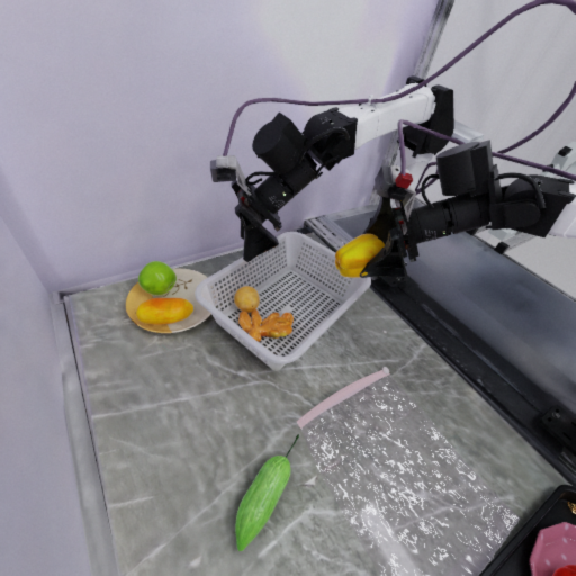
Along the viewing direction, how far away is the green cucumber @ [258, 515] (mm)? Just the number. 442
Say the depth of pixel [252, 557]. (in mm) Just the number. 442
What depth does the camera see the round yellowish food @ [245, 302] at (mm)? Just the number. 706
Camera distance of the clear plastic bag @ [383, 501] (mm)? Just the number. 509
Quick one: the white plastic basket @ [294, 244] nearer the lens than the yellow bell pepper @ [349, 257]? no
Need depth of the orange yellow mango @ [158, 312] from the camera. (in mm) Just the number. 657
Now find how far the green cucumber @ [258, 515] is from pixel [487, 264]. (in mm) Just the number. 997
